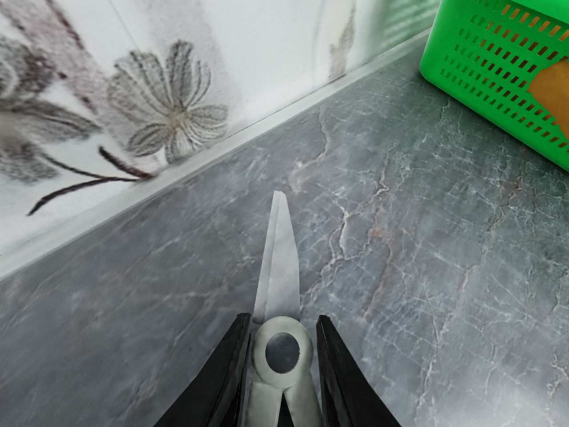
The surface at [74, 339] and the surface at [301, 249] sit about 168 mm from each other.
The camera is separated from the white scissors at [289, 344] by 86 mm.
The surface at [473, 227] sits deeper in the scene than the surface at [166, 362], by 39 mm.
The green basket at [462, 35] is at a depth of 192 mm.
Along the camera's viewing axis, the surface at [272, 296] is 99 mm out.
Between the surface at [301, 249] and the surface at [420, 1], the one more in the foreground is the surface at [301, 249].
